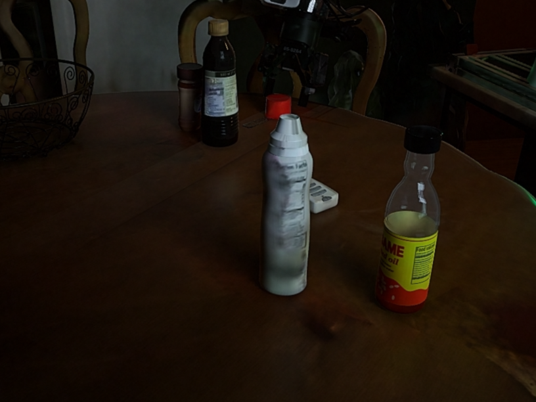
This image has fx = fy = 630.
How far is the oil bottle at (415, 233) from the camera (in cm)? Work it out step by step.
Real size ≈ 5.5 cm
Opposite edges: (383, 229), (437, 236)
Apparent size = √((437 − 383)² + (236 − 229)²) = 54 px
Depth = focal length × real size / apparent size = 630 × 5.5 / 54 = 64.2 cm
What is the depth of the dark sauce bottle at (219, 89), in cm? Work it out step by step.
Real size ≈ 18.7 cm
Opposite edges: (219, 36), (219, 147)
Apparent size = 147 − 36 = 111 px
Depth = focal length × real size / apparent size = 630 × 18.7 / 111 = 106.1 cm
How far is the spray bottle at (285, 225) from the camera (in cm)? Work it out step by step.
Real size ≈ 20.6 cm
Opposite edges: (284, 295), (287, 113)
Apparent size = √((287 − 284)² + (295 − 113)²) = 182 px
Depth = focal length × real size / apparent size = 630 × 20.6 / 182 = 71.3 cm
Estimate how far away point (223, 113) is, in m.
1.068
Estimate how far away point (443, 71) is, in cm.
146.5
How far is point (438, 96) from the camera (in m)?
1.986
